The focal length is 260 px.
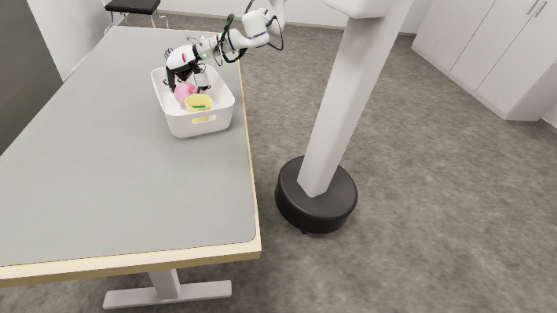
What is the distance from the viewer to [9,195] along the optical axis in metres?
0.525

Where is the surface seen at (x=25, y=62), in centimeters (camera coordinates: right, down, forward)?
(-157.8, -59.2, 145.3)

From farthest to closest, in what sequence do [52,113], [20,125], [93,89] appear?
[20,125] → [93,89] → [52,113]

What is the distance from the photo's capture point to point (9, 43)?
1.330m

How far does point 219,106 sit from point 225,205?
1.288 feet

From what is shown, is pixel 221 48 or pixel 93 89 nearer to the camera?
pixel 221 48

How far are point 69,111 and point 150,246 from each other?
0.543m

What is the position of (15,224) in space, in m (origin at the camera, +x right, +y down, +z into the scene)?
(-0.525, 0.133, 0.488)

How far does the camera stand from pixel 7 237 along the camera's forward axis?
0.471 metres

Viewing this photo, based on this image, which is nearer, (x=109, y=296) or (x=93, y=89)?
(x=93, y=89)

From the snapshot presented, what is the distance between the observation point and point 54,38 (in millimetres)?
1843

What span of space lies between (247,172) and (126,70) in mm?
686

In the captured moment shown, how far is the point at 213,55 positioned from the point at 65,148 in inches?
18.17

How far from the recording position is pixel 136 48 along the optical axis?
1.077m

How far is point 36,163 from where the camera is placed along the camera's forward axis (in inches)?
23.22

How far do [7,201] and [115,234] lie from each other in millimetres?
254

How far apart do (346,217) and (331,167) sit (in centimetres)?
30.1

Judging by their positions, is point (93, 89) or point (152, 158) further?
point (93, 89)

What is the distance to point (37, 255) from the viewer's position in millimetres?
460

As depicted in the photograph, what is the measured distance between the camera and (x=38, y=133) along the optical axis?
653mm

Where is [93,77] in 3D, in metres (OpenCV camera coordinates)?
(-0.680, -0.294, 0.873)

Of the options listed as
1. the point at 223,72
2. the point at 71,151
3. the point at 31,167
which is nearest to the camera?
the point at 31,167

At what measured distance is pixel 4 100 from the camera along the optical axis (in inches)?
52.27
